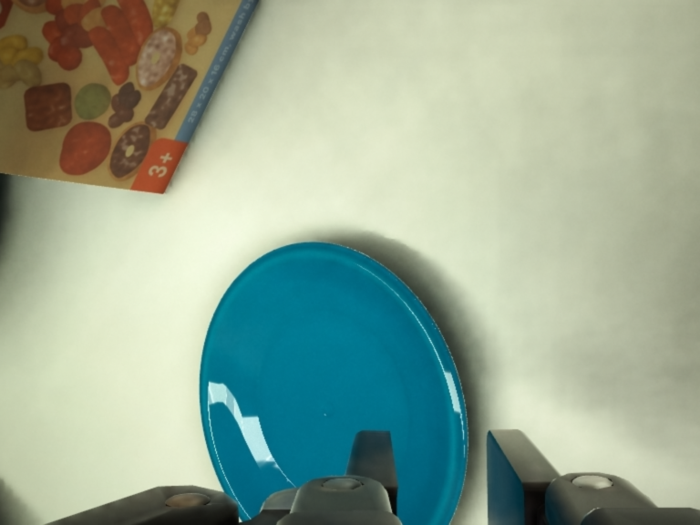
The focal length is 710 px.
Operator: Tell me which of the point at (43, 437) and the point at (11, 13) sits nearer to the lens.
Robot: the point at (11, 13)
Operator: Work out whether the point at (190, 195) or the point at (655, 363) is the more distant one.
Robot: the point at (190, 195)
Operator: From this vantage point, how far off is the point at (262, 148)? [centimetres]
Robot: 23.8 cm
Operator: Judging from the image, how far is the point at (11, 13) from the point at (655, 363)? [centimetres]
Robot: 18.5 cm
